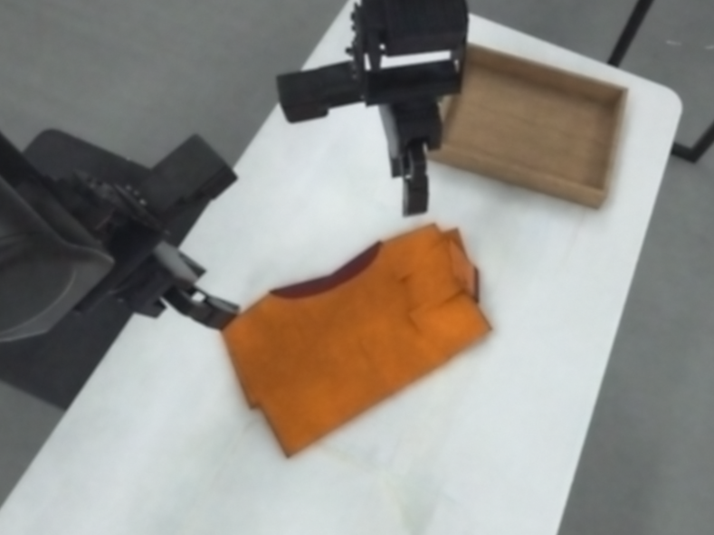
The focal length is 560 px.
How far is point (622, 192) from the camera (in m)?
0.860
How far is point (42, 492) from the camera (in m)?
0.637
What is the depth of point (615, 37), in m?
2.016
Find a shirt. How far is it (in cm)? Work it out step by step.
Location: (313, 328)
Edges: (244, 395), (468, 259)
Size in the image = sqrt((468 - 244)^2 + (395 - 259)^2) = 262 px
Real size ≈ 32.8 cm
Distance = focal length * real size / size in the image = 560 * 32.8 / 262 = 70.1 cm
